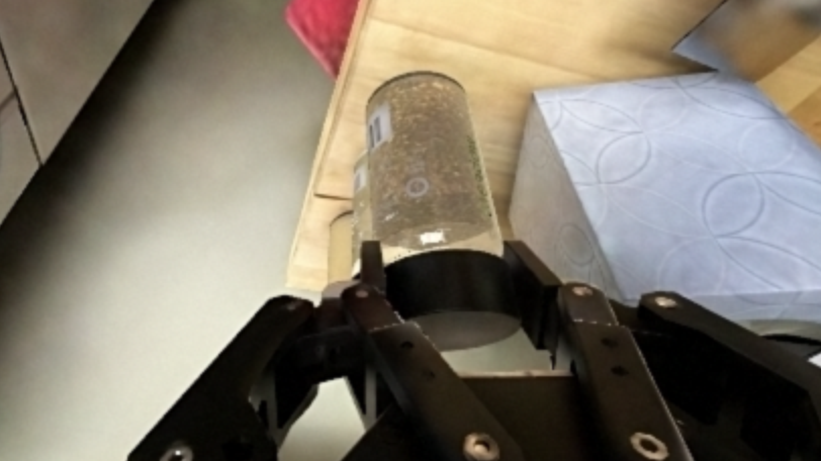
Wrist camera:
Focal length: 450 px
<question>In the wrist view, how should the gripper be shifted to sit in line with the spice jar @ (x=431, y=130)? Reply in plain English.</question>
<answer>Before approaching the spice jar @ (x=431, y=130), the arm must first move 2 mm left and 47 mm up.</answer>
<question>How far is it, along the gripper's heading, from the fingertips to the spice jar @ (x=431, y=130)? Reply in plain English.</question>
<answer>Along the gripper's pointing direction, the spice jar @ (x=431, y=130) lies ahead of the fingertips by 18 mm.</answer>
